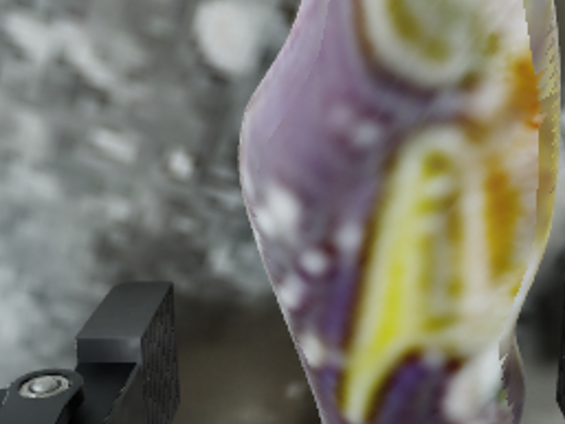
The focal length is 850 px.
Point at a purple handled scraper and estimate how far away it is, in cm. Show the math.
Position in the image: (434, 187)
Endpoints: (240, 161), (557, 161)
Size in pixels = 557 − 240 = 317 px
Real size ≈ 3.3 cm
Distance from the camera = focal length × real size / size in pixels = 850 × 3.3 / 317 = 8.8 cm
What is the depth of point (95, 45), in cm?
10.2
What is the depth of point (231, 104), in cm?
10.6
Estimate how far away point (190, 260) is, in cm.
11.7
